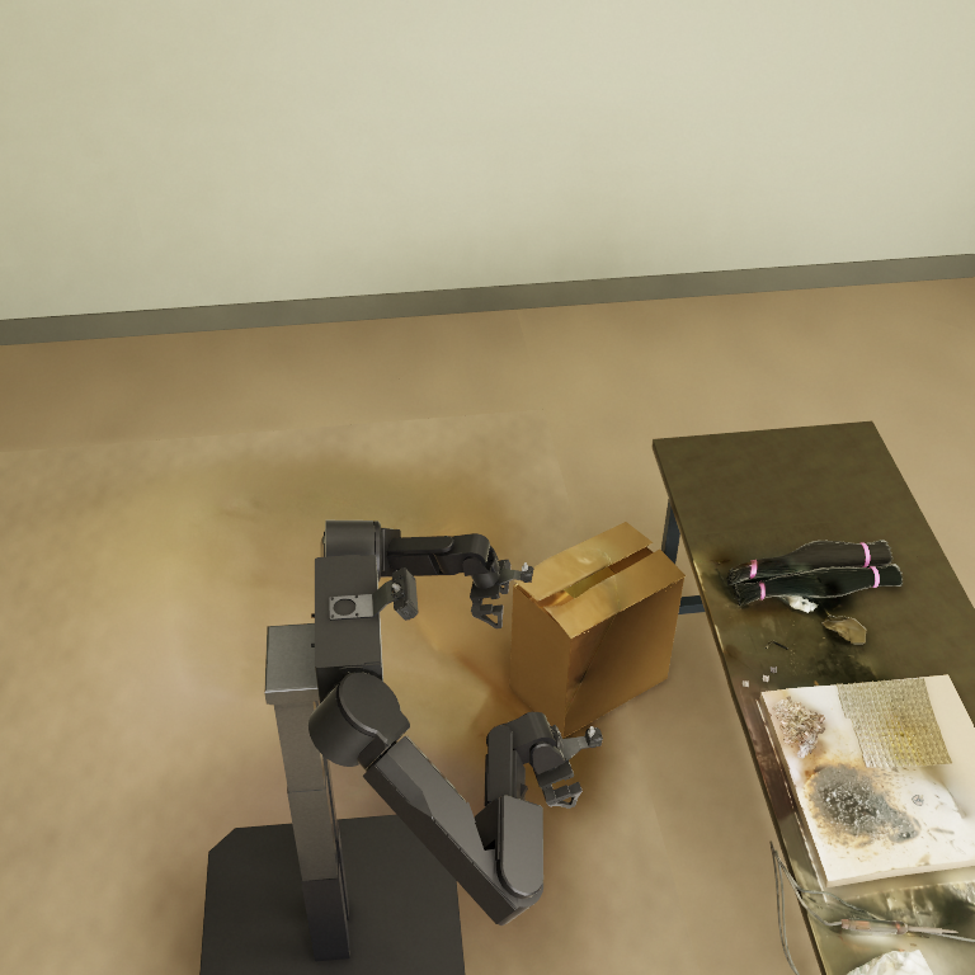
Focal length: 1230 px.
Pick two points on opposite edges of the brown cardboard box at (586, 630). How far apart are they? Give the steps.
Real size ≈ 61.2 cm
Opposite edges: (510, 674), (684, 574)
Apparent size = √((684 - 510)² + (674 - 574)²) = 201 px
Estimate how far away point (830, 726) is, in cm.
263.0
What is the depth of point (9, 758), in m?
3.532
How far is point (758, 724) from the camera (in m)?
2.664
